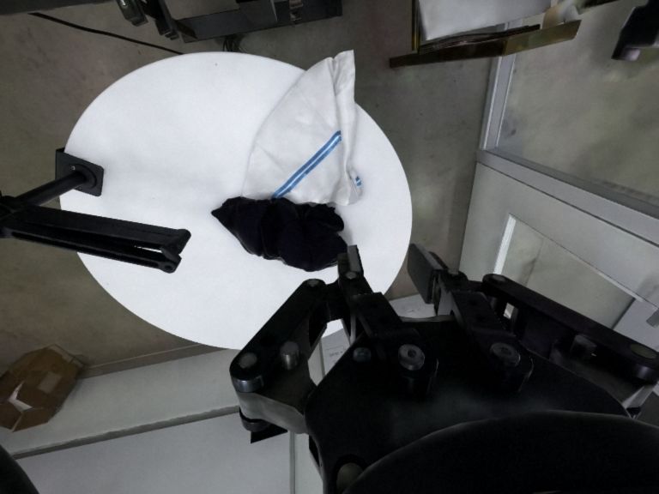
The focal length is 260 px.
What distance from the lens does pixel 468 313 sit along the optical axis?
91mm

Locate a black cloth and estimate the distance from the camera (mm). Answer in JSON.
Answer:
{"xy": [256, 227], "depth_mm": 593}

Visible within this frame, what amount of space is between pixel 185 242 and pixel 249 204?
162 millimetres

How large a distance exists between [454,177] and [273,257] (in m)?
1.235

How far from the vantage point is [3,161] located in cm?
114.6

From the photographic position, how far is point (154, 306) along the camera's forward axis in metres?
0.795

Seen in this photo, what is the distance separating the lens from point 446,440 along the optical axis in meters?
0.039

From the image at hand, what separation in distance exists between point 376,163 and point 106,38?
115.5 cm

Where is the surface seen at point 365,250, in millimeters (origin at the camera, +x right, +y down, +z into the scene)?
(109, 12, 777)

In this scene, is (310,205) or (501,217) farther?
(501,217)

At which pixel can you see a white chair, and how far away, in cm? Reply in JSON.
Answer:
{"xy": [434, 15], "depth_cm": 72.0}

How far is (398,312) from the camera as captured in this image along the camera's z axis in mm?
1856

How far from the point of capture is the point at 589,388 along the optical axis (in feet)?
0.230

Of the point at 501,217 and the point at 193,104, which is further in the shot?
the point at 501,217

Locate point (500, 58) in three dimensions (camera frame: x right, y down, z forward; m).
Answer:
(0.752, -0.828, 1.139)

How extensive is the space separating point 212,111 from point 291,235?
0.303 meters

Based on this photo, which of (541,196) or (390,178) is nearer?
(390,178)

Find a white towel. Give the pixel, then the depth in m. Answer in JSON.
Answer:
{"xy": [293, 133], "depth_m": 0.559}

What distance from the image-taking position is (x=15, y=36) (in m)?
0.935

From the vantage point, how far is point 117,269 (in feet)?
2.327
